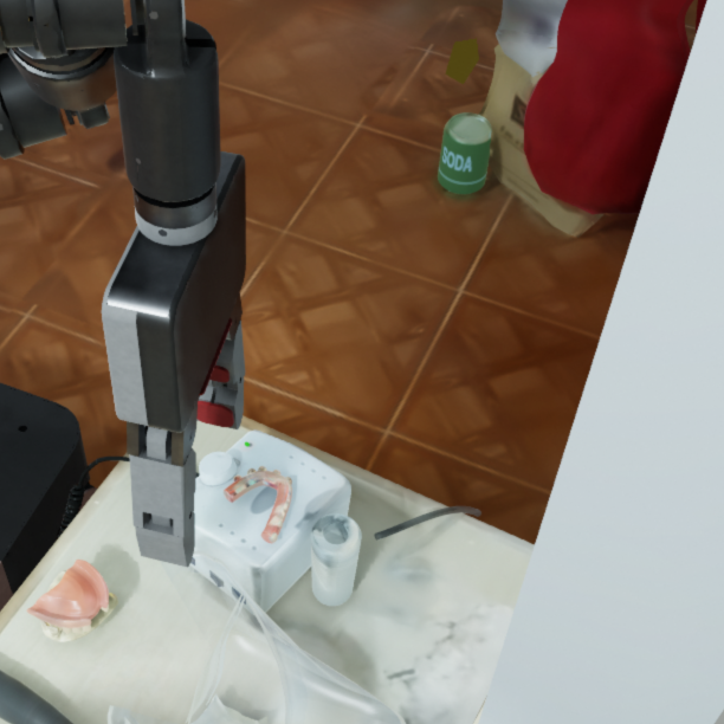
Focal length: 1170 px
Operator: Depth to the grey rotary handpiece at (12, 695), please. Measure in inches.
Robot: 34.5 inches
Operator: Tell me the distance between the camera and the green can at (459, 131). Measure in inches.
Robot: 88.0 inches
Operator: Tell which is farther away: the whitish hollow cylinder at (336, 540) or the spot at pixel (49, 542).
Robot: the spot at pixel (49, 542)
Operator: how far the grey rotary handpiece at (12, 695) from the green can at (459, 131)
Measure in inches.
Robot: 62.6 inches
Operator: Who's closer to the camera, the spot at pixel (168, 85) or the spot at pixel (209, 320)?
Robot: the spot at pixel (168, 85)
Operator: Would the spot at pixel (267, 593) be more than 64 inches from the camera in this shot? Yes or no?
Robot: no
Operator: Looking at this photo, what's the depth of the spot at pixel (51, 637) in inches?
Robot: 35.9 inches
